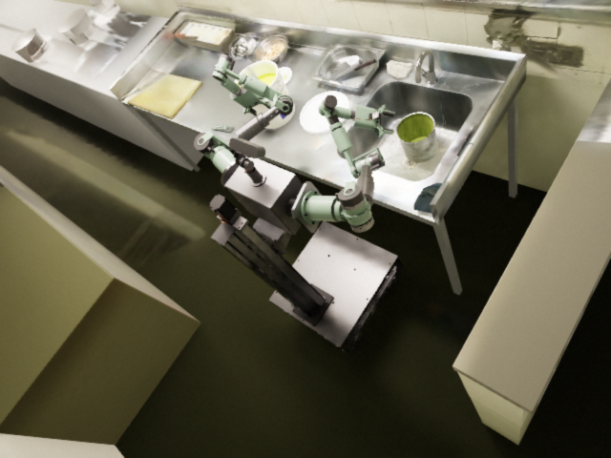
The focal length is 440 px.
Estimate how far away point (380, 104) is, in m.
2.326
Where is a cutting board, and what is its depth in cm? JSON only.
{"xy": [173, 88], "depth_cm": 297.1}
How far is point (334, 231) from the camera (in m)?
2.595
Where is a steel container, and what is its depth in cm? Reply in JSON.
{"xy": [413, 131], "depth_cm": 229.0}
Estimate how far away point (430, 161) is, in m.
2.247
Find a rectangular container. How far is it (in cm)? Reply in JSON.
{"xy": [209, 32], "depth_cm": 303.1}
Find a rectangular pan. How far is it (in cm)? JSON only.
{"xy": [337, 57], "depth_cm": 247.2}
